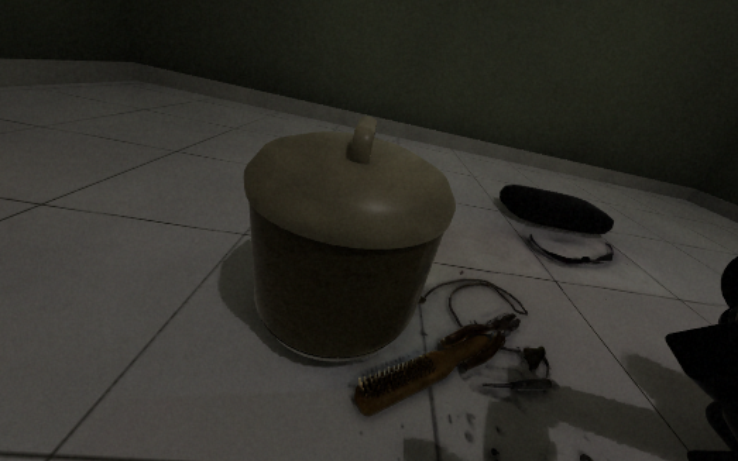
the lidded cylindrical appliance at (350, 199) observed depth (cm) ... 26.0
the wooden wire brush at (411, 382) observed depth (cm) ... 38.8
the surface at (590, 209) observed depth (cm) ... 93.0
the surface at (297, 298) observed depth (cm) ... 32.5
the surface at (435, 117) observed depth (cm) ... 170.1
